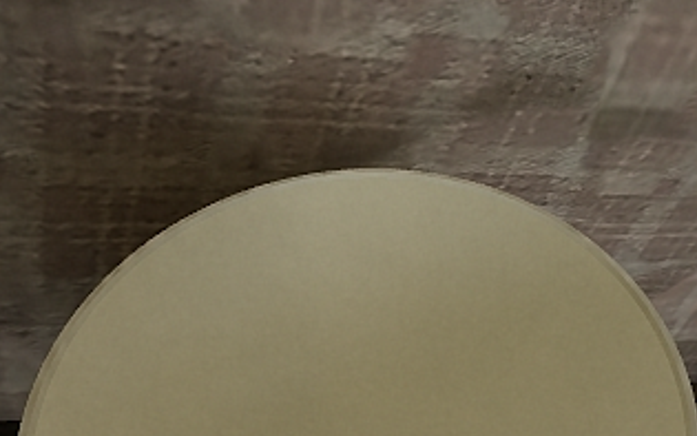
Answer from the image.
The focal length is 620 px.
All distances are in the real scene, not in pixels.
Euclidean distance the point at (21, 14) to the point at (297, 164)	2.6 inches
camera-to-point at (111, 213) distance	6.6 inches
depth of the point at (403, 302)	4.6 inches
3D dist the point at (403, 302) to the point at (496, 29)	3.0 inches
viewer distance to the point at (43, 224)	6.5 inches
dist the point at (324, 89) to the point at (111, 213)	2.5 inches
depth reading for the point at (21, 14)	5.3 inches
